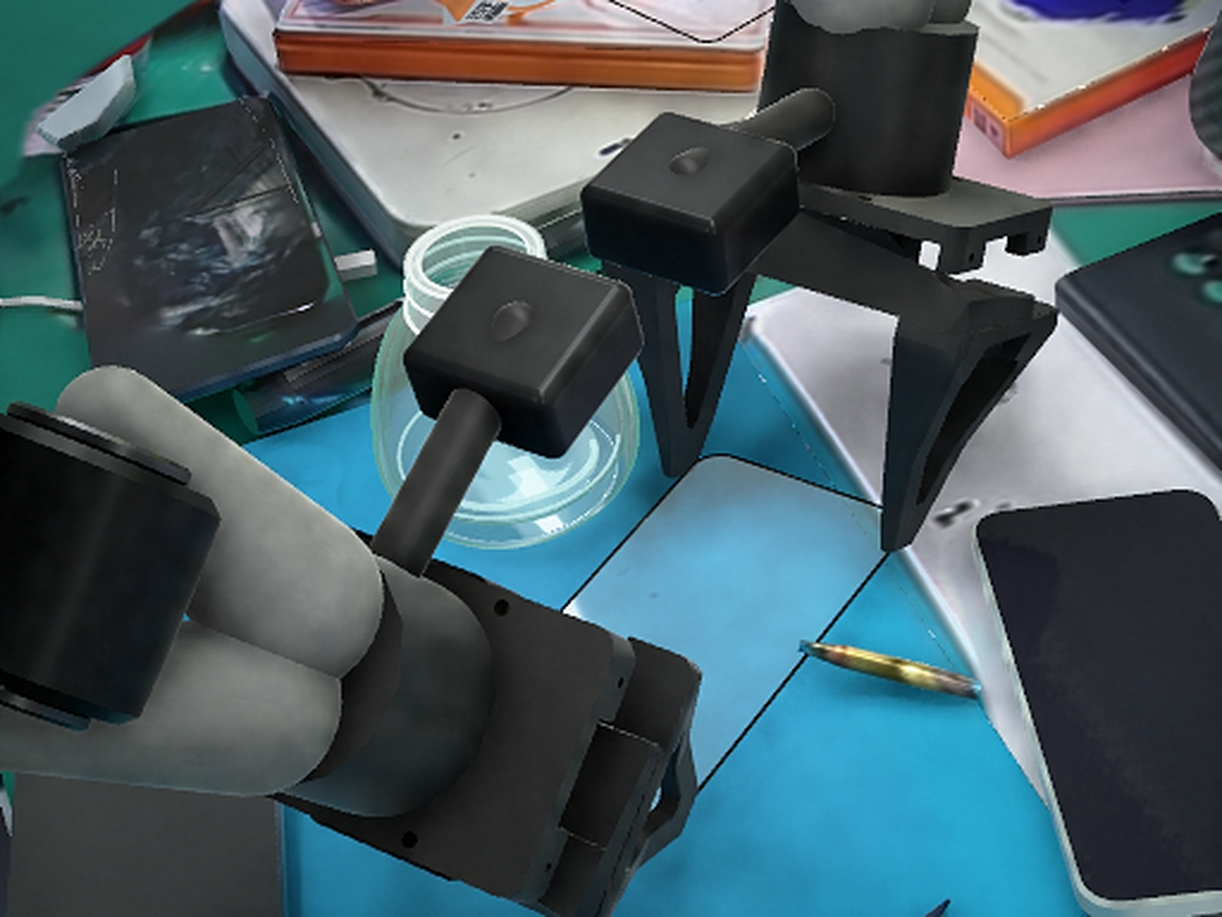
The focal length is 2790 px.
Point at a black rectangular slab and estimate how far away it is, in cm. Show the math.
Pixel: (204, 309)
Opposite edges: (79, 292), (314, 212)
Apparent size = √((314 - 79)² + (292 - 212)²) = 248 px
Actual size ≈ 8.3 cm
Depth = focal length × actual size / apparent size = 2790 × 8.3 / 248 = 93.4 cm
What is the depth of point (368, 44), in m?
0.981
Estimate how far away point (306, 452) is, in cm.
87.1
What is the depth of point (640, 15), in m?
0.937
